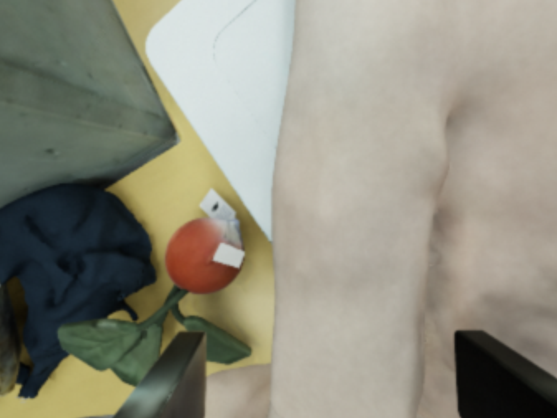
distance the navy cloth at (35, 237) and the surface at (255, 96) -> 294 mm
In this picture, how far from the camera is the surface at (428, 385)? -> 101 mm
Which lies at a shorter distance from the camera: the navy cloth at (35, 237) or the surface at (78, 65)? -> the surface at (78, 65)
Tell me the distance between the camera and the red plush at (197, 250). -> 268 mm
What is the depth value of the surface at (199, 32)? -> 159 mm
